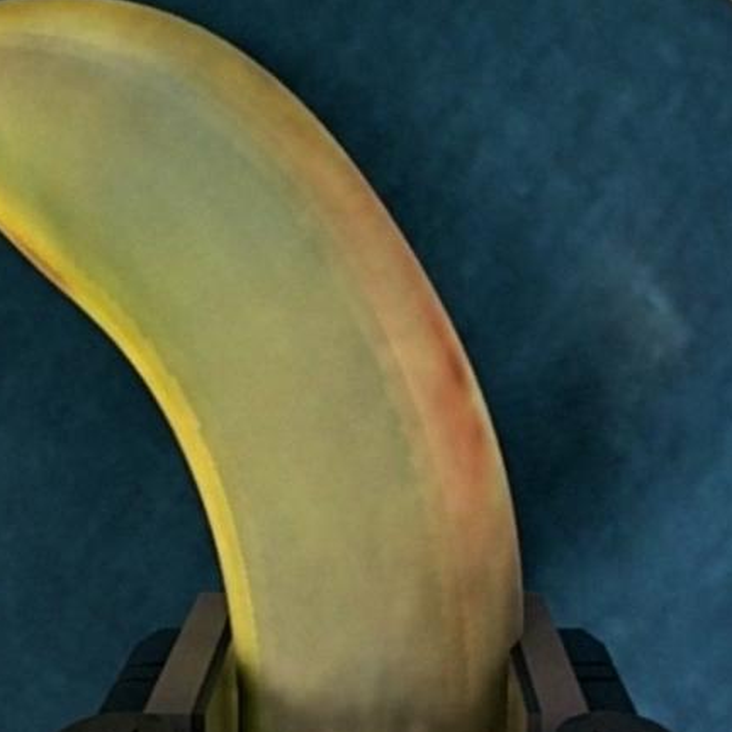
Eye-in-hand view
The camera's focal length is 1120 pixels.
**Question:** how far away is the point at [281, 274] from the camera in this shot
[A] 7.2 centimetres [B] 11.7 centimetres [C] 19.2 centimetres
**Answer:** B

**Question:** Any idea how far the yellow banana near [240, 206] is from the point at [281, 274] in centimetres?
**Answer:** 0.8 centimetres

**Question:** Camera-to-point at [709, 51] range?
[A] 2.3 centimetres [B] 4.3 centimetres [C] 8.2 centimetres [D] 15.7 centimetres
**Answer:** D

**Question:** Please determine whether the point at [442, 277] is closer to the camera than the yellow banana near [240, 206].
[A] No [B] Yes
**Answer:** A

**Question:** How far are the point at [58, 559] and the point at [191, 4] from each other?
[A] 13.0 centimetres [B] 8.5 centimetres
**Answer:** B

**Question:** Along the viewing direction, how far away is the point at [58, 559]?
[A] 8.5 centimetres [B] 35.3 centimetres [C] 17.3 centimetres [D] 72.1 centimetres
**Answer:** C

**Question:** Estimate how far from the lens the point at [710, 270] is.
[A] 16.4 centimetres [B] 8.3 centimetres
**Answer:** A

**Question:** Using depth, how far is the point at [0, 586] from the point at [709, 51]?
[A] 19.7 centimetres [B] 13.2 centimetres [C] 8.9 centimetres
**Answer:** B

